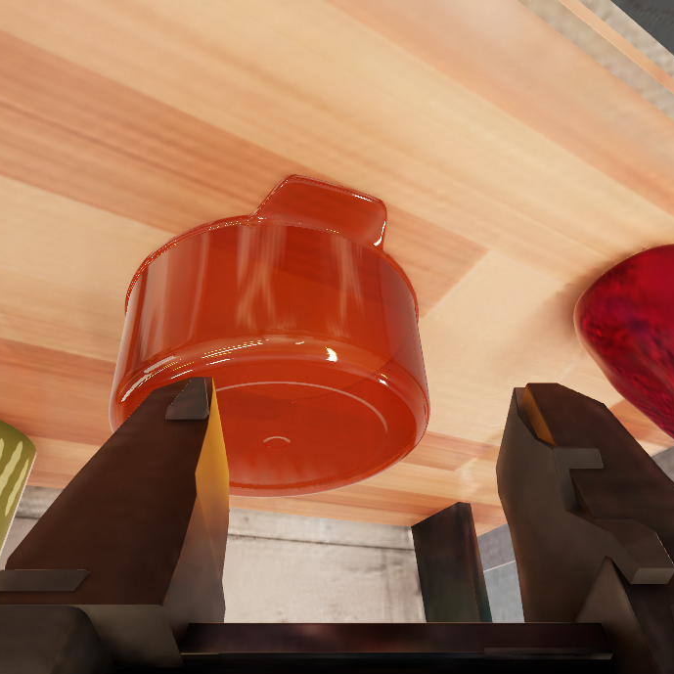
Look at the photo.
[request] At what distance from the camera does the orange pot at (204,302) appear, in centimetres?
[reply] ~10.4 cm.
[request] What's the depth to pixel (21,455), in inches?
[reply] ~7.3 in.
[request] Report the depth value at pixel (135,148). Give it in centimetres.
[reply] ~10.4 cm.
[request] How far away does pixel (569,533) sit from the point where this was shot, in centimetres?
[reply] ~6.2 cm.
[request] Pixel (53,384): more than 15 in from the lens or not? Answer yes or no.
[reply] No.
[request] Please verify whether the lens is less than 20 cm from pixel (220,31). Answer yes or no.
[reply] Yes.
